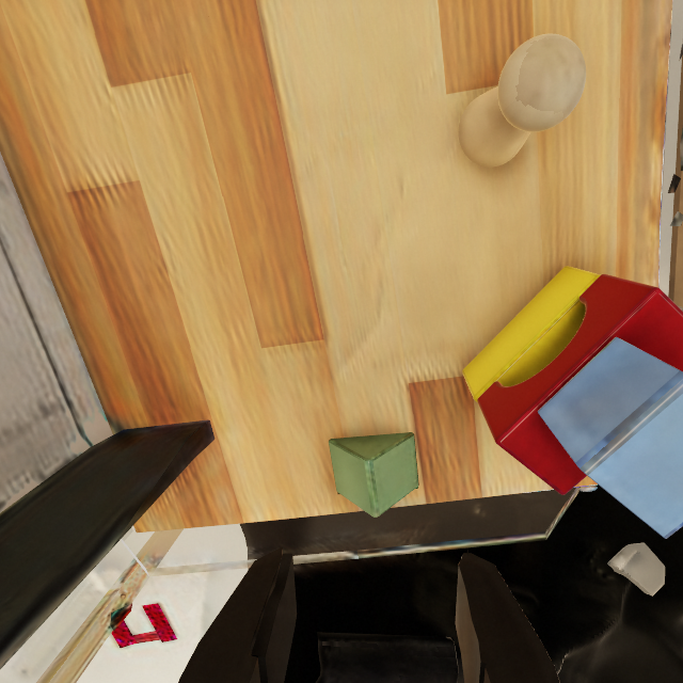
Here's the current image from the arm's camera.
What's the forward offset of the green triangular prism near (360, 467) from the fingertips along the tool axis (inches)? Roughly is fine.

2 inches

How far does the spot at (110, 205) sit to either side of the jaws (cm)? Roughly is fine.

11 centimetres to the left

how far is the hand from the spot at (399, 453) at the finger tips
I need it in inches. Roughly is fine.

2 inches

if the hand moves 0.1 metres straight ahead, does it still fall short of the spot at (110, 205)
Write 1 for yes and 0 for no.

0

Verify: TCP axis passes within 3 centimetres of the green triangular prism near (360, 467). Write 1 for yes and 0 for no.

1

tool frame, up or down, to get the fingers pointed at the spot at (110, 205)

up

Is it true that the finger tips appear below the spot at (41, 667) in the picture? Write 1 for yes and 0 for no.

0

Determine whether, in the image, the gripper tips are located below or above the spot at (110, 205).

below

